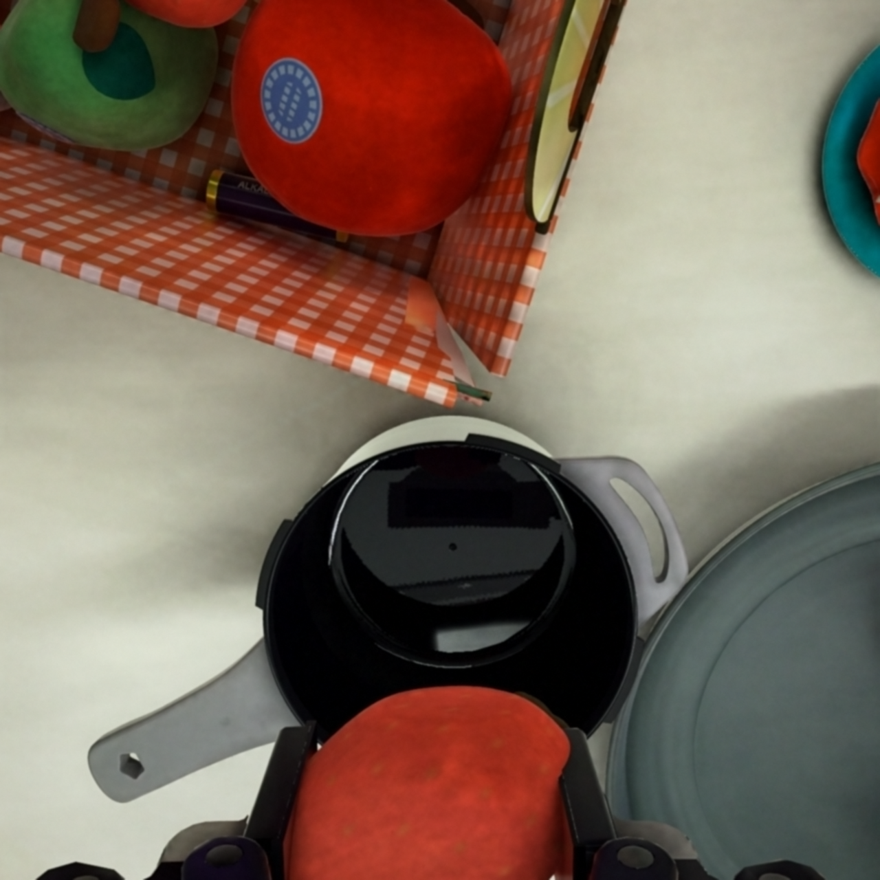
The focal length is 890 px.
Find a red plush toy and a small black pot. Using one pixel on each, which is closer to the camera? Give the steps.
Red plush toy: at (353, 112), depth ≈ 23.8 cm
Small black pot: at (521, 562), depth ≈ 34.6 cm
Compare the depths: 23.8 < 34.6
Closer: red plush toy
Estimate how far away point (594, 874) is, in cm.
12.3
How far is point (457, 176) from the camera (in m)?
0.262
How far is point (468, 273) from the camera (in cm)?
27.7
